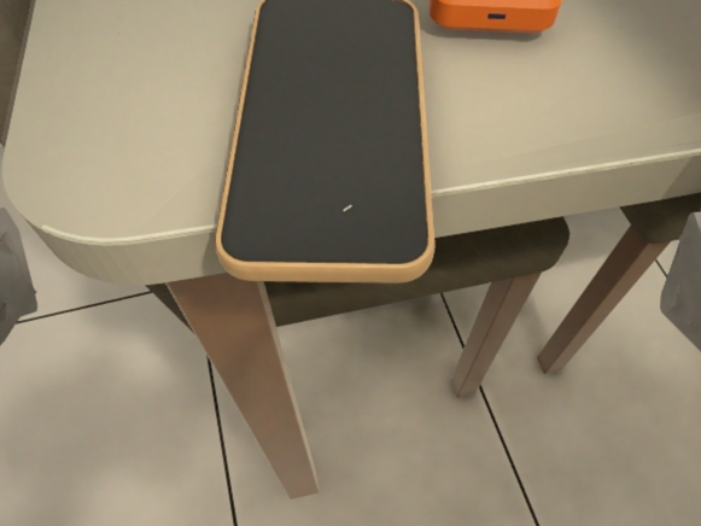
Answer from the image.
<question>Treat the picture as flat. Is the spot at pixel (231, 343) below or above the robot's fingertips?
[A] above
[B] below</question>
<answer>[B]</answer>
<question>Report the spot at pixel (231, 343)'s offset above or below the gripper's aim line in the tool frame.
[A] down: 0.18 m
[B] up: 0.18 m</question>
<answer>[A]</answer>
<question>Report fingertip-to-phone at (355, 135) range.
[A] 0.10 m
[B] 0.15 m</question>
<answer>[B]</answer>
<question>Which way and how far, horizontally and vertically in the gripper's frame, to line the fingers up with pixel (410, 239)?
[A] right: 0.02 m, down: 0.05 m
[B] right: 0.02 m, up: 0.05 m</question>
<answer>[A]</answer>
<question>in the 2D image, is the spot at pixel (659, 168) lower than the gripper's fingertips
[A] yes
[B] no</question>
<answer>[B]</answer>
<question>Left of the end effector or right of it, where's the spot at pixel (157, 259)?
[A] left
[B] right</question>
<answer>[A]</answer>
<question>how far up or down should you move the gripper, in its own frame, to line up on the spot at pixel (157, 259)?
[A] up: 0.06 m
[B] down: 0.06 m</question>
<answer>[B]</answer>
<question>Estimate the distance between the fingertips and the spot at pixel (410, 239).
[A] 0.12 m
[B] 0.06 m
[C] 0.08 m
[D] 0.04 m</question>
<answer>[A]</answer>
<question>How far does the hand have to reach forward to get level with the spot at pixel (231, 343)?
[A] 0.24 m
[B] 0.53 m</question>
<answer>[A]</answer>
